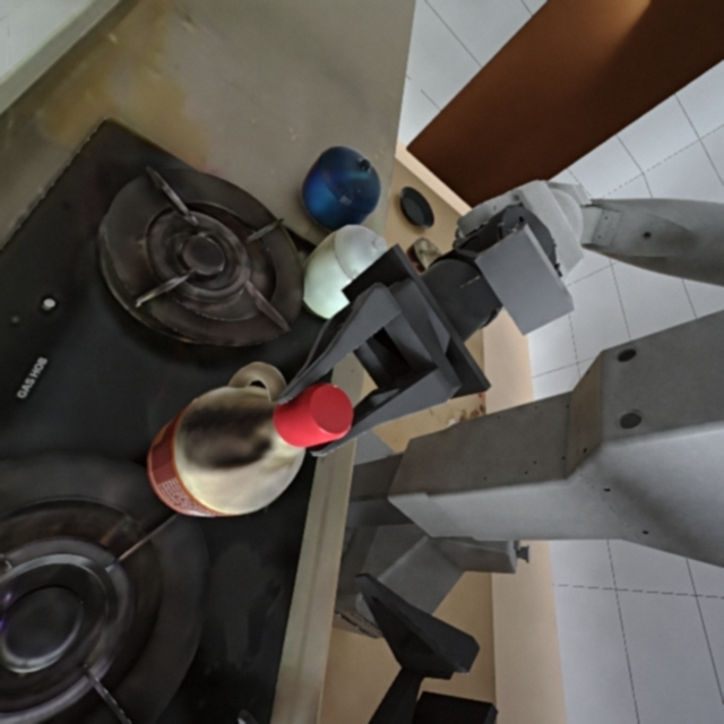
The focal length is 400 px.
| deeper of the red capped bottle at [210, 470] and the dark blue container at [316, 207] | The dark blue container. |
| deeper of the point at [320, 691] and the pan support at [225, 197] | The pan support at [225, 197]. |
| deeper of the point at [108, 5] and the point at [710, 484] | The point at [108, 5]. |
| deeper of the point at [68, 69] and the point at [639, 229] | The point at [639, 229]. |
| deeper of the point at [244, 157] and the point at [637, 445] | The point at [244, 157]. |
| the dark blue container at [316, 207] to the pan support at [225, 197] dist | 6.9 inches. |
